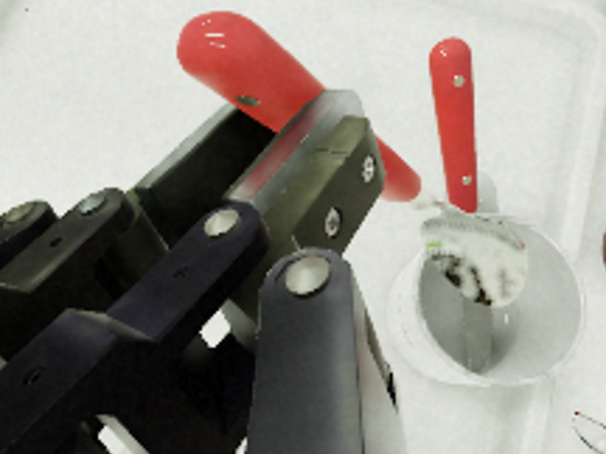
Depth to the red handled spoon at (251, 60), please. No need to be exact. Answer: 9cm
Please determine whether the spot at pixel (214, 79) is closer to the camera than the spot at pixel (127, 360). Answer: No
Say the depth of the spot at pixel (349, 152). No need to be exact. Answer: 10cm
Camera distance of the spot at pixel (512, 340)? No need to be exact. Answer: 35cm
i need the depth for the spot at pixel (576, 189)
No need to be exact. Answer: 36cm
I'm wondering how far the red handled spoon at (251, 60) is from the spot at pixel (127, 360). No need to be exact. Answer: 5cm
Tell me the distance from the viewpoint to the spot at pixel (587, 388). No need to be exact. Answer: 36cm
